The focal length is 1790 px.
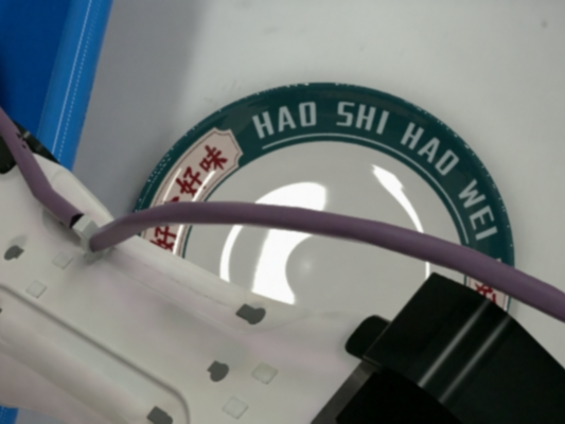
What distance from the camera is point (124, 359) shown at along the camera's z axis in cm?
45.6

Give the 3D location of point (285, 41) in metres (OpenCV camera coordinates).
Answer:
(0.002, -0.085, 0.893)

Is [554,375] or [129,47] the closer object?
[554,375]

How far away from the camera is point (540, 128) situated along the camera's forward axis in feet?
2.845

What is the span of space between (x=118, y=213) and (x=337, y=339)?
45.3 centimetres

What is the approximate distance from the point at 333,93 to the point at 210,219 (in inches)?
17.39

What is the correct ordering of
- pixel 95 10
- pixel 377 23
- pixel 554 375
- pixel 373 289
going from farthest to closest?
1. pixel 377 23
2. pixel 373 289
3. pixel 95 10
4. pixel 554 375

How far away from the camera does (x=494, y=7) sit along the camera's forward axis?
0.893 m

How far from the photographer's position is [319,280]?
83.9 cm

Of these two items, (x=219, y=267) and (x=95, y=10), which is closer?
(x=95, y=10)

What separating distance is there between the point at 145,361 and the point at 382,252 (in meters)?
0.401

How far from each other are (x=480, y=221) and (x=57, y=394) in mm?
386

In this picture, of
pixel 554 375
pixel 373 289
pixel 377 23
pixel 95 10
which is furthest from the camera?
pixel 377 23

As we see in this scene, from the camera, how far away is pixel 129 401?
0.447 meters

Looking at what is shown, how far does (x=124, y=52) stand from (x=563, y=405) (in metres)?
0.527

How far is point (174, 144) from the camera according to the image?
0.854 meters

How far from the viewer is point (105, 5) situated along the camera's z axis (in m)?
0.764

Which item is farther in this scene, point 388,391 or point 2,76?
point 2,76

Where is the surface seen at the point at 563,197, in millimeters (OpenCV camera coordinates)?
(134, -7, 853)

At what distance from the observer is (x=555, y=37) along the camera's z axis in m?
0.885

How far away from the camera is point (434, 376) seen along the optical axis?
15.57 inches

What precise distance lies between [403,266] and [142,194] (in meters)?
0.127

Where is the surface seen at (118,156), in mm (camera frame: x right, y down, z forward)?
(-80, -27, 874)
